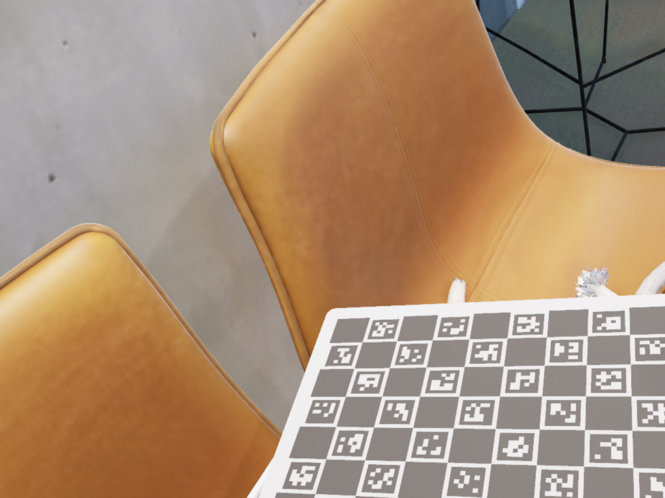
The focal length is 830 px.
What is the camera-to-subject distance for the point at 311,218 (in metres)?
0.525

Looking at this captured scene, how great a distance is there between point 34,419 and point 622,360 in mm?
289

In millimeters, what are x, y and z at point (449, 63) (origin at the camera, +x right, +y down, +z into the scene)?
(98, -155, 695)

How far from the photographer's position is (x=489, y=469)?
37.0 cm

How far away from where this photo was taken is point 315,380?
1.469ft

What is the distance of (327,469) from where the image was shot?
39.6cm

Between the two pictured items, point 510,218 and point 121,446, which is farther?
point 510,218

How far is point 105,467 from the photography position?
44.6cm

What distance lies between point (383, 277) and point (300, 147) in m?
0.139

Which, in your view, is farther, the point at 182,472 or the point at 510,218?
the point at 510,218

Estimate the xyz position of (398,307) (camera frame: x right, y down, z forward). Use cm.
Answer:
(3.8, 3.3, 47.6)

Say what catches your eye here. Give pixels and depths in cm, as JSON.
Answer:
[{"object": "black wire-legged seat", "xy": [619, 146], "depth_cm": 205.8}, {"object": "thick white rope", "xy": [460, 297], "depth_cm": 67.1}, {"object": "braided white rope", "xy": [591, 280], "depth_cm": 64.3}]

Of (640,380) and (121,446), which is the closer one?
(640,380)

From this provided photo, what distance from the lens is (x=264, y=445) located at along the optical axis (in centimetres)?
53.1

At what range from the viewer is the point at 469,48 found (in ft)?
2.353

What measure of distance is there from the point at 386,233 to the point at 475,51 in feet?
0.682

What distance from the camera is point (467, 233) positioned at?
0.728 metres

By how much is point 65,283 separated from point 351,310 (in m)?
0.160
